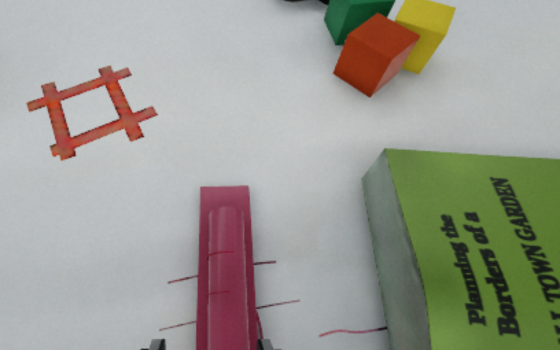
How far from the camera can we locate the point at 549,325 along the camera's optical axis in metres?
0.220

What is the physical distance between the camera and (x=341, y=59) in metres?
0.364

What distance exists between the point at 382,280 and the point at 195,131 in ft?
0.689

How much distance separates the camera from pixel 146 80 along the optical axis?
33.4 centimetres

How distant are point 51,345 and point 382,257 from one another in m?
0.254

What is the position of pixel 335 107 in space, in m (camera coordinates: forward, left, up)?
(0.357, -0.047, 0.068)

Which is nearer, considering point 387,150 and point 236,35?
point 387,150

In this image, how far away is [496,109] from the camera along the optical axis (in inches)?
15.39

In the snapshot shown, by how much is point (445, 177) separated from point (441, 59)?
21.0 centimetres

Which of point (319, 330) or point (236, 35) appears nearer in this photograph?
point (319, 330)

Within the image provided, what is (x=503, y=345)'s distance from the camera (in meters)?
0.209

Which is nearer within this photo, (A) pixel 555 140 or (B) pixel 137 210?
(B) pixel 137 210

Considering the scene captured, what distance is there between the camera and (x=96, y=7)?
38.5 centimetres

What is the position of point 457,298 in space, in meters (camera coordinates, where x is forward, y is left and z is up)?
(0.213, -0.097, -0.074)

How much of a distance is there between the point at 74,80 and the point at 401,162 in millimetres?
336

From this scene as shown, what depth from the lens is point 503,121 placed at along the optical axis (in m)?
0.383

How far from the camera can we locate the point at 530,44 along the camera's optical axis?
0.458 metres
